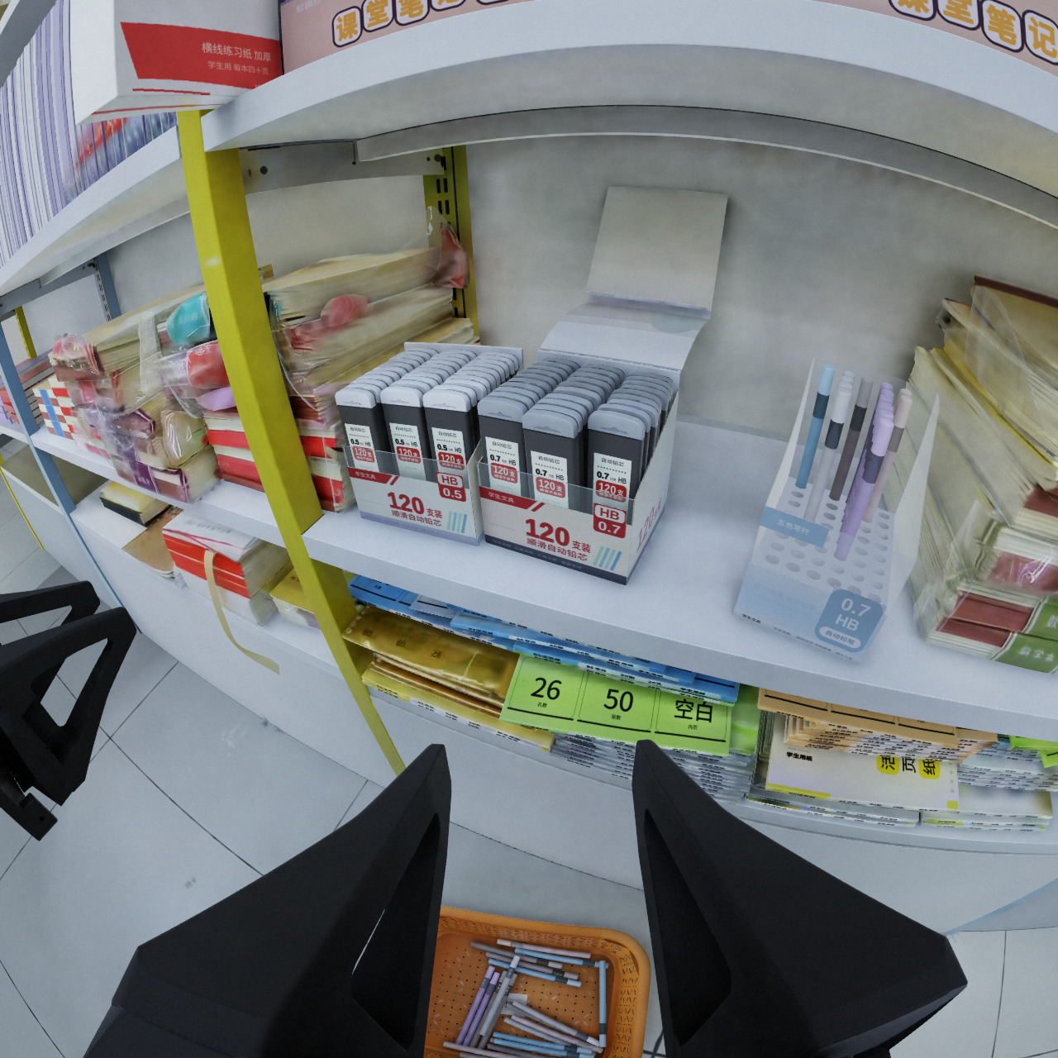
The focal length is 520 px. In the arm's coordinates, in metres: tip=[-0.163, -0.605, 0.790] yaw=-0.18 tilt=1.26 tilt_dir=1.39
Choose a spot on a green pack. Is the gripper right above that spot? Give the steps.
Green pack: pixel (566, 701)
Spot straight below the gripper: (552, 968)
Offset right in the picture ≈ 0.017 m
Offset up in the picture ≈ 0.179 m
Picture right, in the arm's axes = (cos(yaw), sin(yaw)) = (cos(-0.18), sin(-0.18)) = (0.984, -0.179)
Picture up, in the arm's axes = (-sin(yaw), cos(yaw)) = (0.179, 0.984)
Move = offset right × picture right + offset up × picture up = 0.017 × (0.984, -0.179) + 0.179 × (0.179, 0.984) = (0.049, 0.173) m
Goal = tip + move = (-0.163, -0.605) + (0.049, 0.173) = (-0.114, -0.432) m
Length of the move = √(0.049² + 0.173²) = 0.180 m
Lined up (within 0.02 m)? 0.180 ≥ 0.02, so no
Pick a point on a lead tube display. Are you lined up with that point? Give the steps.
Lead tube display: pixel (645, 281)
Spot straight below the gripper: (552, 968)
Offset right in the picture ≈ 0.098 m
Offset up in the picture ≈ 0.394 m
Picture right, in the arm's axes = (cos(yaw), sin(yaw)) = (cos(-0.18), sin(-0.18)) = (0.984, -0.179)
Picture up, in the arm's axes = (-sin(yaw), cos(yaw)) = (0.179, 0.984)
Move = offset right × picture right + offset up × picture up = 0.098 × (0.984, -0.179) + 0.394 × (0.179, 0.984) = (0.167, 0.370) m
Goal = tip + move = (-0.163, -0.605) + (0.167, 0.370) = (0.004, -0.235) m
Length of the move = √(0.167² + 0.370²) = 0.406 m
Lined up (within 0.02 m)? 0.406 ≥ 0.02, so no
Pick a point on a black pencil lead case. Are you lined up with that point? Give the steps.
Black pencil lead case: pixel (547, 440)
Spot straight below the gripper: (552, 968)
Offset right in the picture ≈ 0.007 m
Offset up in the picture ≈ 0.217 m
Picture right, in the arm's axes = (cos(yaw), sin(yaw)) = (cos(-0.18), sin(-0.18)) = (0.984, -0.179)
Picture up, in the arm's axes = (-sin(yaw), cos(yaw)) = (0.179, 0.984)
Move = offset right × picture right + offset up × picture up = 0.007 × (0.984, -0.179) + 0.217 × (0.179, 0.984) = (0.046, 0.212) m
Goal = tip + move = (-0.163, -0.605) + (0.046, 0.212) = (-0.117, -0.393) m
Length of the move = √(0.046² + 0.212²) = 0.217 m
Lined up (within 0.02 m)? 0.217 ≥ 0.02, so no
